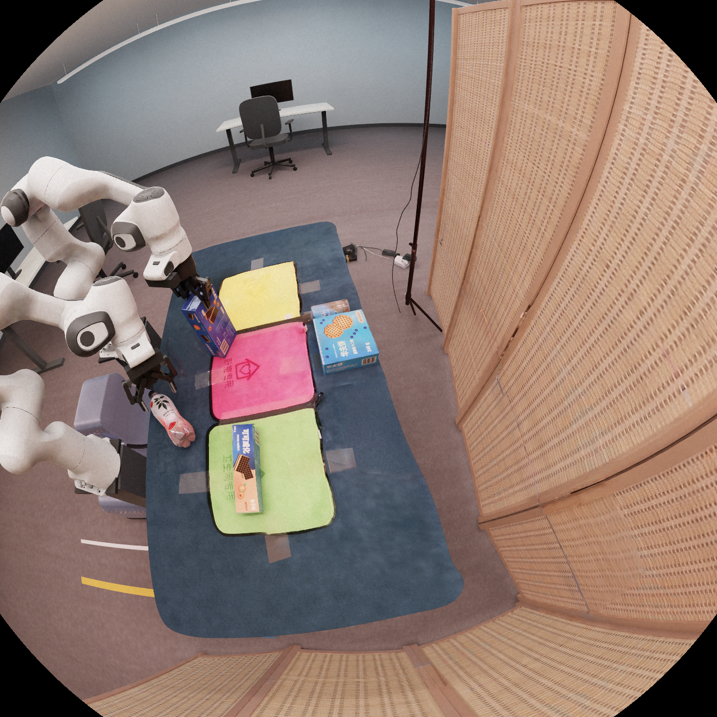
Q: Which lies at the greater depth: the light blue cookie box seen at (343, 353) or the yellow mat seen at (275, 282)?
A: the yellow mat
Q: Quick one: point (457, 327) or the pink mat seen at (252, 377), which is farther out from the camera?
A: point (457, 327)
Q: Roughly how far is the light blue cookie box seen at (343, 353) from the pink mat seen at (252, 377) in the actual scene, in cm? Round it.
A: 27 cm
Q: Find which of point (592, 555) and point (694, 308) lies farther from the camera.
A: point (592, 555)
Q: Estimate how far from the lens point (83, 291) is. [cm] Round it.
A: 62 cm
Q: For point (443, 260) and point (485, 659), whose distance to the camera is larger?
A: point (443, 260)
